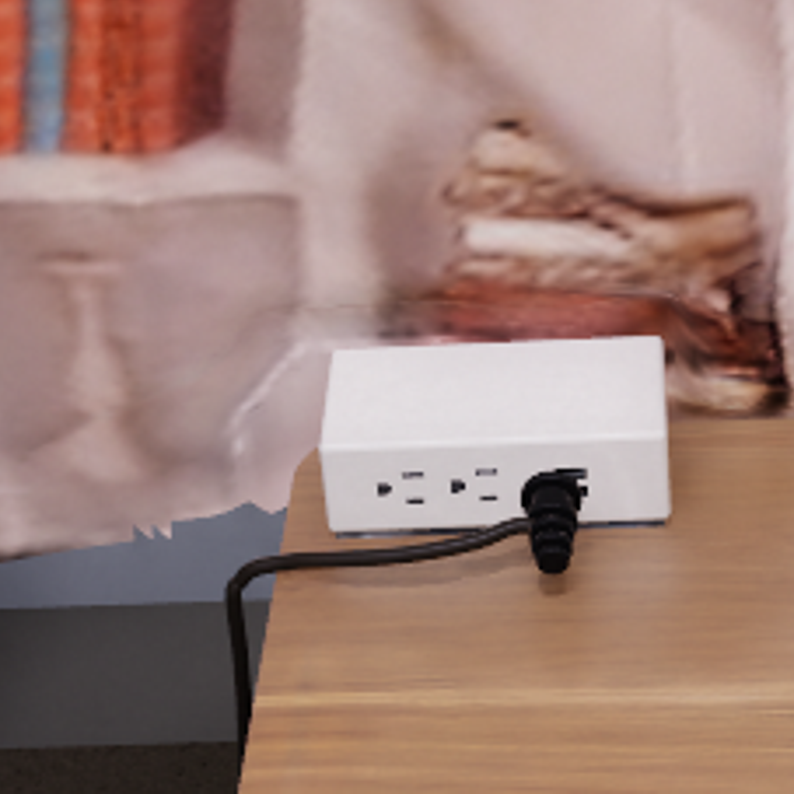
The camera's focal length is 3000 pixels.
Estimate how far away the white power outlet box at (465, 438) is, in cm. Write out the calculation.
Real size ≈ 13.9 cm
Opposite edges: (318, 445), (667, 430)
Size in the image = √((667 − 318)² + (445 − 430)²) = 349 px
Distance = focal length × real size ÷ size in the image = 3000 × 13.9 ÷ 349 = 119.5 cm
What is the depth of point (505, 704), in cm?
113.1
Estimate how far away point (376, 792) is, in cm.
109.6
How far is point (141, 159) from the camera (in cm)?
121.5
